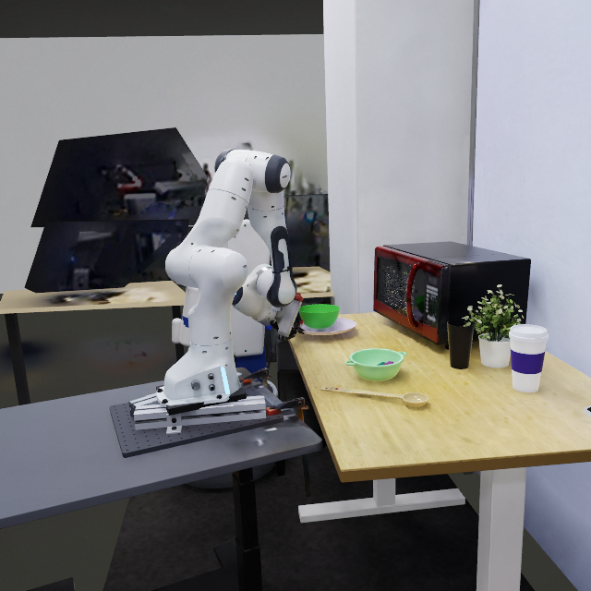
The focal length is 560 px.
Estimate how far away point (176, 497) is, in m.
2.492
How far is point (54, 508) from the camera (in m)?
1.121
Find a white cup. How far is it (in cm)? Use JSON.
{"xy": [522, 364], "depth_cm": 145.6}
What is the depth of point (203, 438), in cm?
136.8
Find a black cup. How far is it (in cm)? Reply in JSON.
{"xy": [462, 344], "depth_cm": 163.7}
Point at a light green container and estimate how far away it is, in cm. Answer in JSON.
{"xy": [372, 357], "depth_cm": 170.0}
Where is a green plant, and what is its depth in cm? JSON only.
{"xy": [488, 342], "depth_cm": 164.3}
